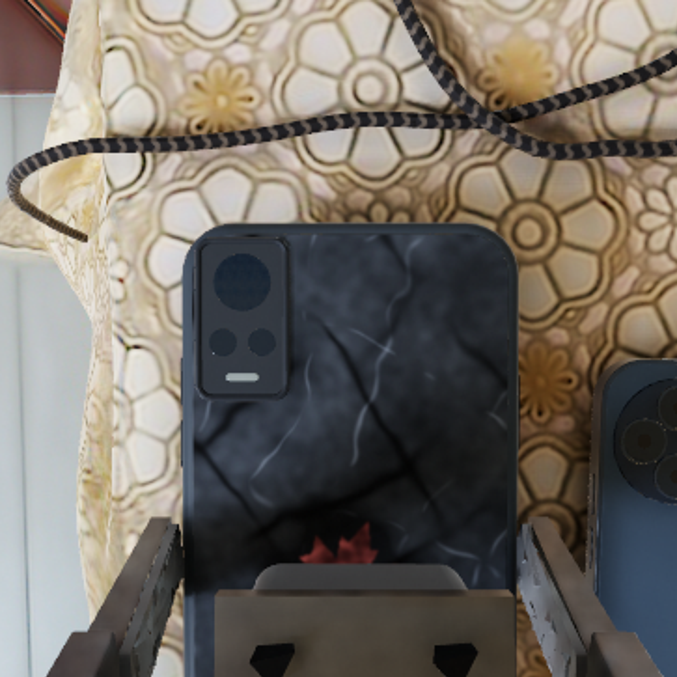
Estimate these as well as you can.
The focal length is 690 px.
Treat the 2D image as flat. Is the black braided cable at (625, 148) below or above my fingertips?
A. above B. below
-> A
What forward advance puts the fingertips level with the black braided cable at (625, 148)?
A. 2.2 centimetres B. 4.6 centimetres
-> B
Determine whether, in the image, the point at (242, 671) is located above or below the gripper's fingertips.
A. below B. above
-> A
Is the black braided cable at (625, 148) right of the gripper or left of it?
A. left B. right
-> B
